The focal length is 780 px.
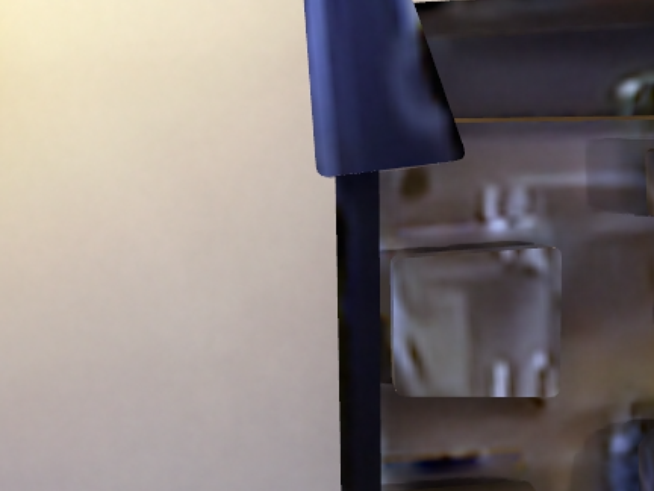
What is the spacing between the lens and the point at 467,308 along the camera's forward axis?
94 mm

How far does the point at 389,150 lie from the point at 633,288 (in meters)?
0.048

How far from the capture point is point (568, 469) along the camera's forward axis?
0.330ft

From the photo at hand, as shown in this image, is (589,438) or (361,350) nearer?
(361,350)

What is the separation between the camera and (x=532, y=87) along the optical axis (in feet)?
0.316

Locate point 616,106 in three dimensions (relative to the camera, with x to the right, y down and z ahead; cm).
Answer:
(3.5, -1.7, 9.8)

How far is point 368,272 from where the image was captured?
6.9cm

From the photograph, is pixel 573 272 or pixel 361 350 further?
pixel 573 272

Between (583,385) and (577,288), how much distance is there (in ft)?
0.040

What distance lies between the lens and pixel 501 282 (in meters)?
0.094

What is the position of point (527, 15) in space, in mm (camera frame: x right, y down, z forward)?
(22, -25, 88)

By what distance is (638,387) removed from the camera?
99 mm

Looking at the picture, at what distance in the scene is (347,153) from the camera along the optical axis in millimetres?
66

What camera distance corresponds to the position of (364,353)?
0.071 meters

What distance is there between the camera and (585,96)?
97 millimetres

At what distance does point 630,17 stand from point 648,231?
0.026 meters

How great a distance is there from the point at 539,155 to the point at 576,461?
3.9cm

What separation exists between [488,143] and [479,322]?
22 millimetres

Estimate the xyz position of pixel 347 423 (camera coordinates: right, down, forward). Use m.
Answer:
(0.002, 0.016, 0.072)

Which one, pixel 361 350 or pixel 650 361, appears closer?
pixel 361 350
